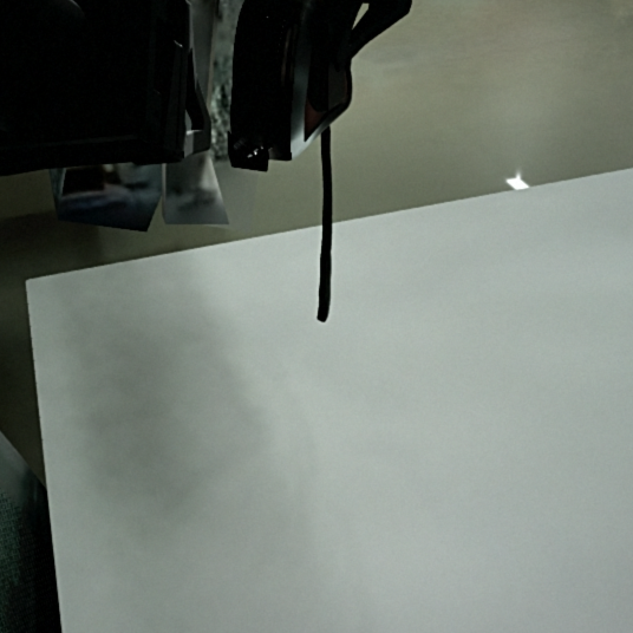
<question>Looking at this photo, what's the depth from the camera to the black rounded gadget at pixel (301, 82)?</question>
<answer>Close to 54.4 centimeters.</answer>
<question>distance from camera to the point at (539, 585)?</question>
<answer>Approximately 62.1 centimeters.</answer>
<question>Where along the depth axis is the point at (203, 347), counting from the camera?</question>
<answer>Approximately 85.9 centimeters.</answer>
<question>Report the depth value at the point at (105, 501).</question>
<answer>70.1 centimeters or so.</answer>
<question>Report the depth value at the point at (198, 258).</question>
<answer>Depth: 99.5 centimeters.</answer>
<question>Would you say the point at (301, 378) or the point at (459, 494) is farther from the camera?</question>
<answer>The point at (301, 378) is deeper.</answer>
